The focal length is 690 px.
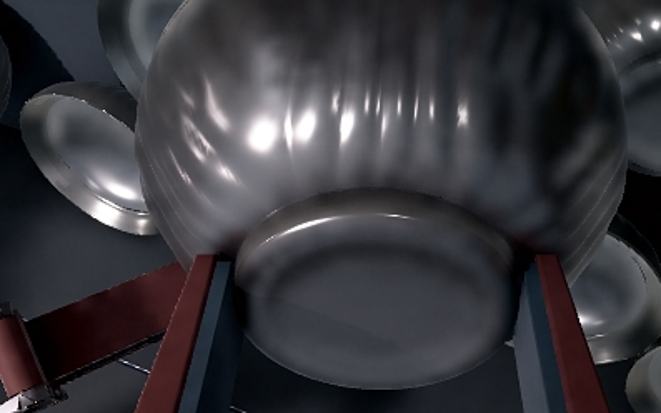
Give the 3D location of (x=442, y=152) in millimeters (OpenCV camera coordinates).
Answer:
(19, -9, 119)

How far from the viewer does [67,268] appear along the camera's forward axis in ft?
1.593

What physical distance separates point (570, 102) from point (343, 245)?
5.1cm

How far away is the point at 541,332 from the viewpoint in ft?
0.392

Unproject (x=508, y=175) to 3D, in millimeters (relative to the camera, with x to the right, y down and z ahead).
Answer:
(32, -6, 122)

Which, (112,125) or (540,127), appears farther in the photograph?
(112,125)

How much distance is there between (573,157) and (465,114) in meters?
0.026

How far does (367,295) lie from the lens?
0.447ft

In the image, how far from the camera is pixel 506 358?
1.435 feet

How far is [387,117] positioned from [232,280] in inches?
1.78

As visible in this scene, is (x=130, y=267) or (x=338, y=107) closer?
(x=338, y=107)

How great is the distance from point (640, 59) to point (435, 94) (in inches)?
6.89

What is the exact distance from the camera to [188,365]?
12.0 cm

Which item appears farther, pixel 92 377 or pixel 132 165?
pixel 132 165

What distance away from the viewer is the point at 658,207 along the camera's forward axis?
353 mm

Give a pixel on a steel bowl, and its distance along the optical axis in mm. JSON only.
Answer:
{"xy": [348, 165], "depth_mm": 121}

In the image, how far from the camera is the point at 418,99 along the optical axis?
0.118 meters

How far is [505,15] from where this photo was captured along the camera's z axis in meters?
0.123
